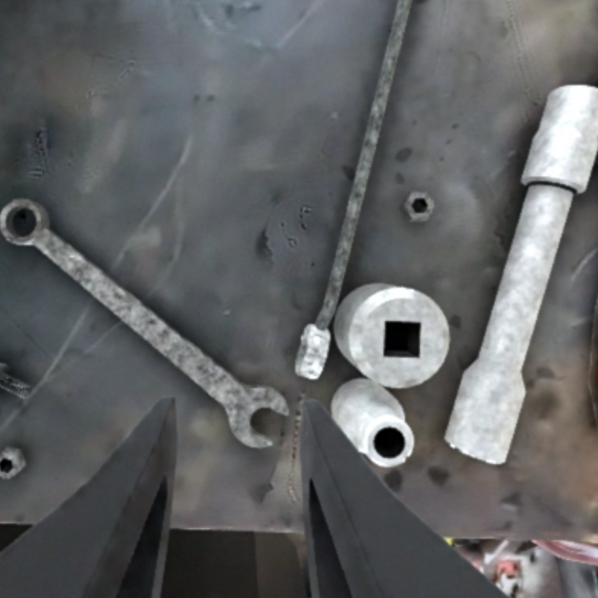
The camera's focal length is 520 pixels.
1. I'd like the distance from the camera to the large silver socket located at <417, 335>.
19.6 cm
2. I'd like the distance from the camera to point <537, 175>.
21.0 cm
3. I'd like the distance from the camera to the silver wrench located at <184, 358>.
20.9 cm
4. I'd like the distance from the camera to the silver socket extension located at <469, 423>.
21.3 cm
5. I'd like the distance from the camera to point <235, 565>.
56.4 cm
